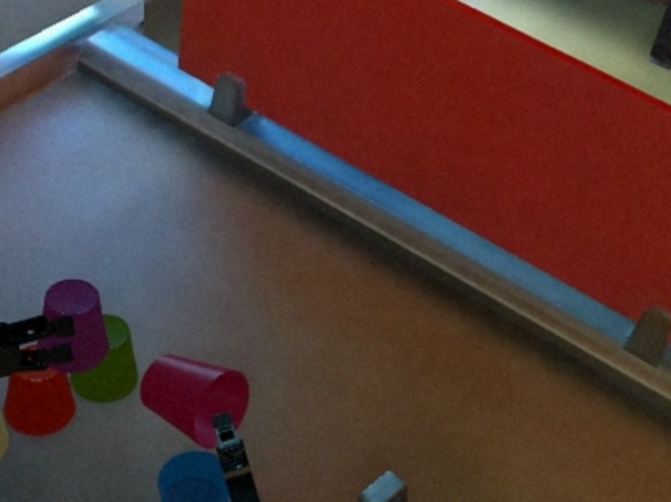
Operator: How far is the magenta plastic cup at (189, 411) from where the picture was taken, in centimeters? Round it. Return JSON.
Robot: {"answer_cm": 112}
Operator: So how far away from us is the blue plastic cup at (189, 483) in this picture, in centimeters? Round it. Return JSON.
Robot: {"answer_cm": 130}
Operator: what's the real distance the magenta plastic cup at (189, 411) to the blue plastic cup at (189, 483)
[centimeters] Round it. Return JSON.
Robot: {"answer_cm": 21}
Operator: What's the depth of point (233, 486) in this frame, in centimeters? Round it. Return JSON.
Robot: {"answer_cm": 110}
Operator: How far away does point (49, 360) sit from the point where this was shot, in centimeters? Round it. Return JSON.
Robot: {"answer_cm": 122}
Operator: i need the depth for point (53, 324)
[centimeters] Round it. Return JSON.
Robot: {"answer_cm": 116}
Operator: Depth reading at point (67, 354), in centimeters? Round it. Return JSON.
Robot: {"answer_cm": 123}
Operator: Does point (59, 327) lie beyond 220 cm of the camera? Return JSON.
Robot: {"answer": false}
